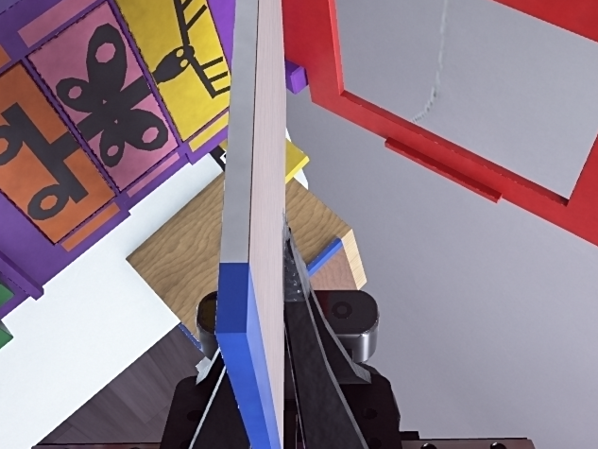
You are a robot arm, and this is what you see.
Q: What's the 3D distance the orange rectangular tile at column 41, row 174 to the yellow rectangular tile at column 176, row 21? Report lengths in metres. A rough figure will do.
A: 0.08
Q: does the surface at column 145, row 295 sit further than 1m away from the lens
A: No
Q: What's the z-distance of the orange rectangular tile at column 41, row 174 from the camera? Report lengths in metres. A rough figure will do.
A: 0.28
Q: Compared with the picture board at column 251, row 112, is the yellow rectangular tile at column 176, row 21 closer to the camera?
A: No
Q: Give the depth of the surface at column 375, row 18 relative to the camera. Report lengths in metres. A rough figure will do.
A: 1.01
